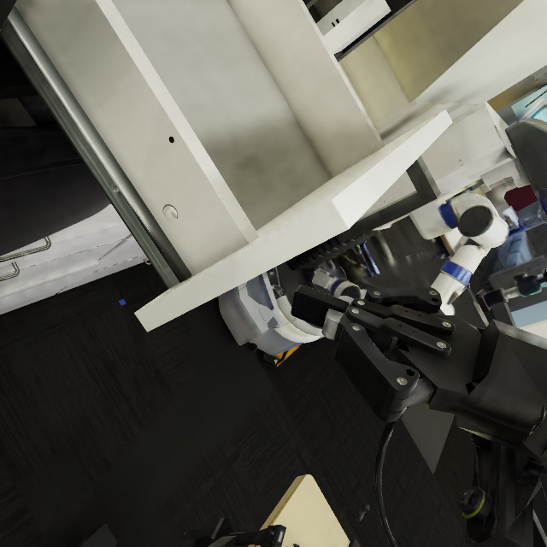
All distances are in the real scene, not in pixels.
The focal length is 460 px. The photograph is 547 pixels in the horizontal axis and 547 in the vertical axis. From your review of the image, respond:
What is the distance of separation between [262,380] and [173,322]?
53.3cm

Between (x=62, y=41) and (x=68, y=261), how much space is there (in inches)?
37.92

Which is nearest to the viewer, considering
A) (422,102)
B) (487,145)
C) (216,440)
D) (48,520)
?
(48,520)

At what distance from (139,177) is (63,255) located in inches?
34.99

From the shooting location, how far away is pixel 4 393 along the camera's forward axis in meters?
1.354

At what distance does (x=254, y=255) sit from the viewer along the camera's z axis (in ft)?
0.772

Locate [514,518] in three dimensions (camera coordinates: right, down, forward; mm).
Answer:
(142, 144, 270)

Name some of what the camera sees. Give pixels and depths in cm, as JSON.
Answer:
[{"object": "counter drawer", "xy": [32, 273], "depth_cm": 106.5}]

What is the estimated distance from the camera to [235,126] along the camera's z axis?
413mm

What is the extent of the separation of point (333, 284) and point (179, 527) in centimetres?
110.2

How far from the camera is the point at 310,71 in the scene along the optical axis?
0.481 meters

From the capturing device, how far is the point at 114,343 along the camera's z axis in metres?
1.679

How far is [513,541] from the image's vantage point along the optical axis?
0.263 meters

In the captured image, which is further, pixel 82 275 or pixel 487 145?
pixel 487 145

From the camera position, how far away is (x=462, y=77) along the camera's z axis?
156.5cm

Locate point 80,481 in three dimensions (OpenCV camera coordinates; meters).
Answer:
(-0.592, 0.640, 1.411)

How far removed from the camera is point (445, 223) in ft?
5.660

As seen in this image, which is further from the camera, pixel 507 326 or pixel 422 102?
pixel 422 102
